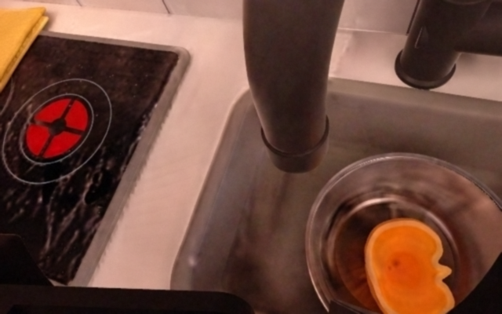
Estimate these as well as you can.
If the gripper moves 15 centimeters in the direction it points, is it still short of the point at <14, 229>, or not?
Nope
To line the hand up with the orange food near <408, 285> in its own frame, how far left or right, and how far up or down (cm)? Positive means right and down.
(9.1, 2.1)
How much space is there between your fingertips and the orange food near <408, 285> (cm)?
10.0
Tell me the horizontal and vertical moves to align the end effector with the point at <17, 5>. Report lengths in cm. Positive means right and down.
(-25.4, -13.5)
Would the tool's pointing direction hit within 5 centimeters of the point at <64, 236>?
Nope
